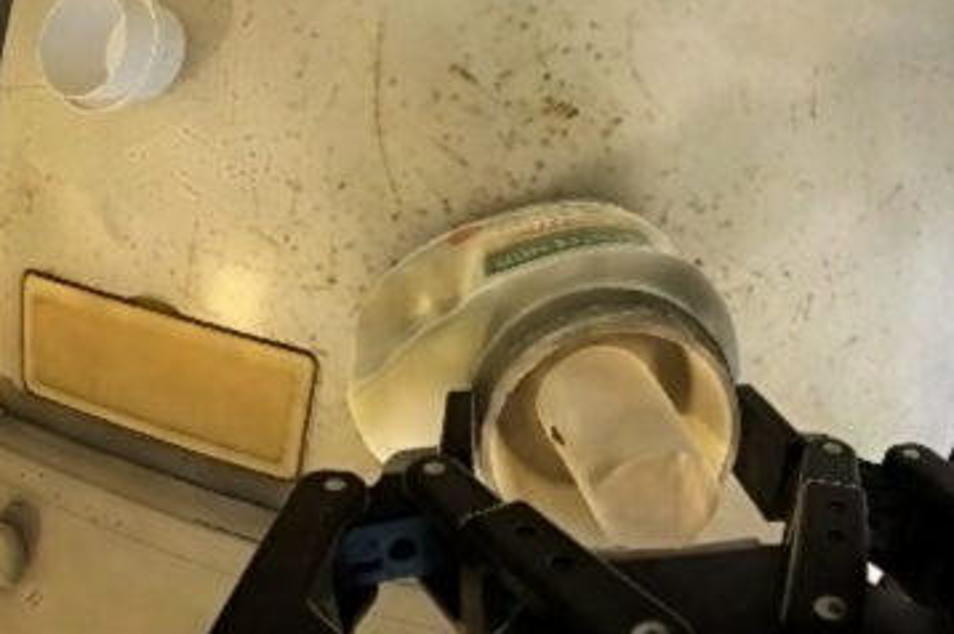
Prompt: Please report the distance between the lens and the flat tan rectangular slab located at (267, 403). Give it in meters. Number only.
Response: 0.356

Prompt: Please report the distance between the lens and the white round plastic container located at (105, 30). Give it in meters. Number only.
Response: 0.277

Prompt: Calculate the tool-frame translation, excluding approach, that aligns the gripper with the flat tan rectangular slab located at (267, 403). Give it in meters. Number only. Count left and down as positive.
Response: [0.164, 0.081]

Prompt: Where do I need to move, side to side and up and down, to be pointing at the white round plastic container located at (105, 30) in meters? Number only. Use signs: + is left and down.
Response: [0.251, -0.152]

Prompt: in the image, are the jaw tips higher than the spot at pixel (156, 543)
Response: yes

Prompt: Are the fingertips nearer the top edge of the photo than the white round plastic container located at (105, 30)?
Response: no

